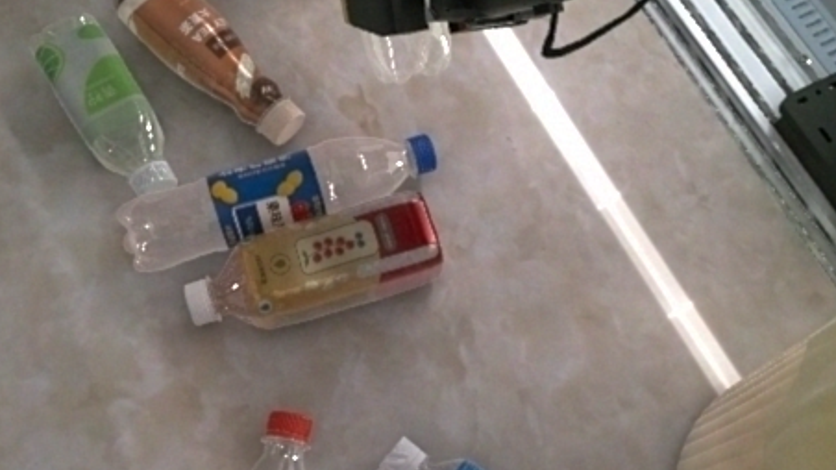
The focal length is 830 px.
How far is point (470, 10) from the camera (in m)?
0.477
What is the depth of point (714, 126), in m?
0.712
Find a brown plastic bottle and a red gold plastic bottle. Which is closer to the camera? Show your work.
Brown plastic bottle: pixel (191, 36), depth ~ 64.1 cm
Red gold plastic bottle: pixel (391, 254), depth ~ 57.9 cm
Depths: 57.9 < 64.1
Closer: red gold plastic bottle
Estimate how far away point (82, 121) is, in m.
0.611
